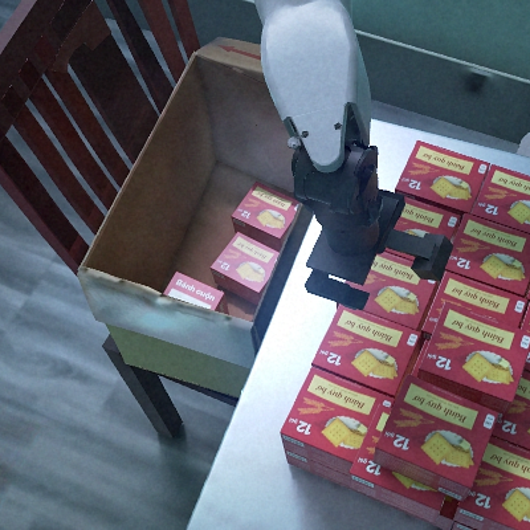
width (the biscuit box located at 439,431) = 11 centimetres
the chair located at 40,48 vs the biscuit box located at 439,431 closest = The biscuit box
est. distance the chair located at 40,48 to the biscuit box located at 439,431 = 77 centimetres
